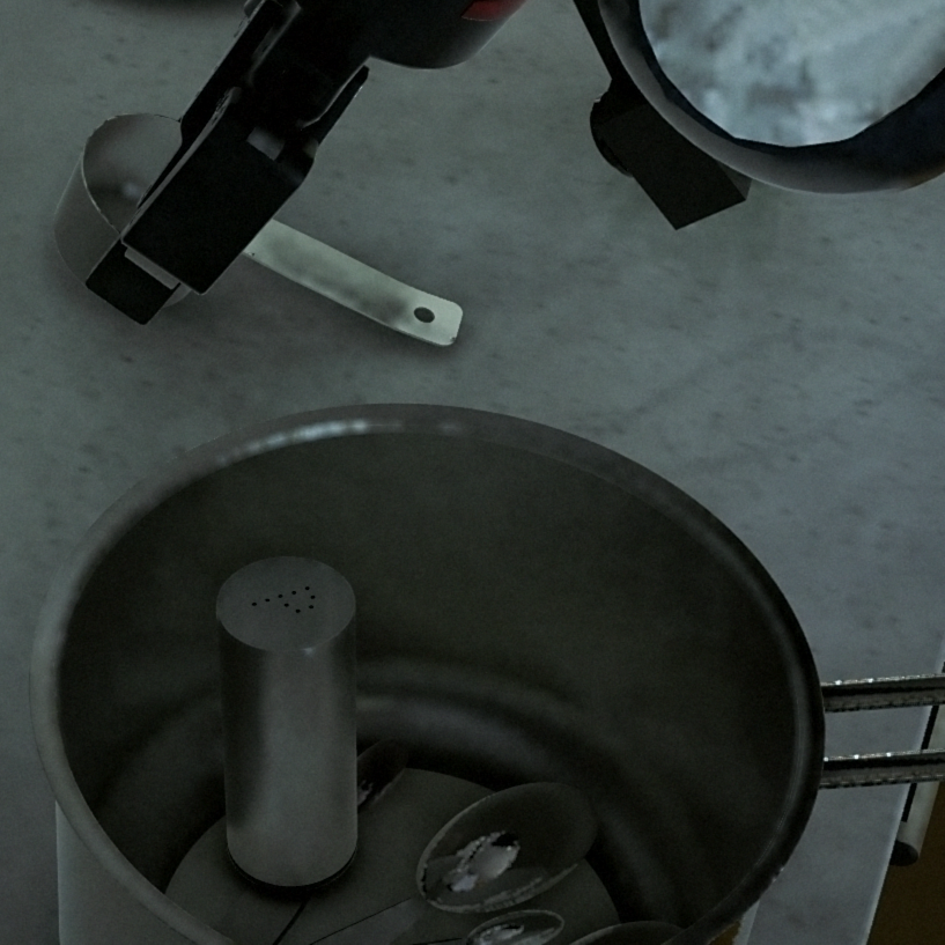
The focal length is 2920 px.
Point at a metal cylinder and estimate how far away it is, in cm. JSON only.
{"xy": [267, 626], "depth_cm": 66.6}
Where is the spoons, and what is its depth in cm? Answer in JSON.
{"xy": [517, 866], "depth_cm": 71.3}
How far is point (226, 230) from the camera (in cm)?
76.4
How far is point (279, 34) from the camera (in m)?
0.765
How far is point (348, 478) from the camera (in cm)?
70.4
